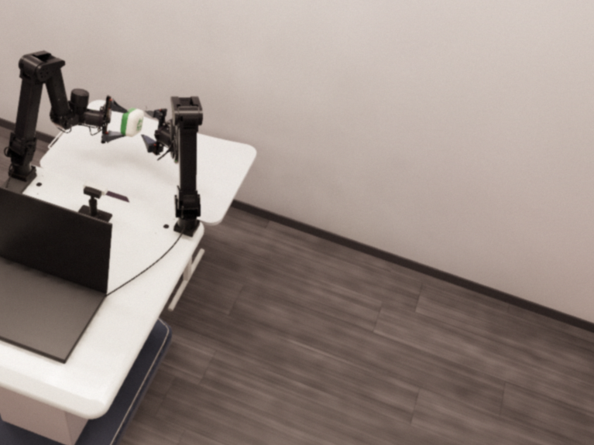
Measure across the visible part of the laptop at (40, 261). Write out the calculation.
Real span ≈ 40.9 cm
Opposite edges: (12, 344), (60, 205)
Span in pixels = √((60 − 12)² + (344 − 205)²) = 147 px
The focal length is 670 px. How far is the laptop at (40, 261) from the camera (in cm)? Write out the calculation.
Depth = focal length × real span ÷ span in pixels = 670 × 40.9 ÷ 147 = 186.4 cm
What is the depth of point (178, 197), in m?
2.107
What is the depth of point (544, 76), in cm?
232.6
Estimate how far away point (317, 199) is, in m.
3.124
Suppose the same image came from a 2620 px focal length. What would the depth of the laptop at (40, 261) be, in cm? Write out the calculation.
Depth = focal length × real span ÷ span in pixels = 2620 × 40.9 ÷ 147 = 729.0 cm
